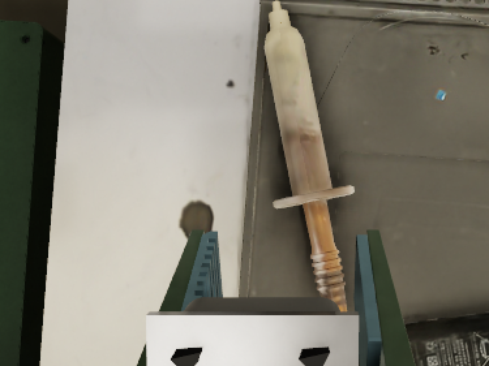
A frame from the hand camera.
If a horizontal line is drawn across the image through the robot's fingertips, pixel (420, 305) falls below it.
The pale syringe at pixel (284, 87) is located 11.5 cm from the end effector's fingertips.
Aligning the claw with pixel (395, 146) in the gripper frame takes 4.5 cm right and 1.4 cm down.
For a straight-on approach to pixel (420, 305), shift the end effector 5.6 cm right and 7.5 cm down.
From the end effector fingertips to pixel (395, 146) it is 12.6 cm.
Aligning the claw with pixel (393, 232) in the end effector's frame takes 4.4 cm right and 4.7 cm down.
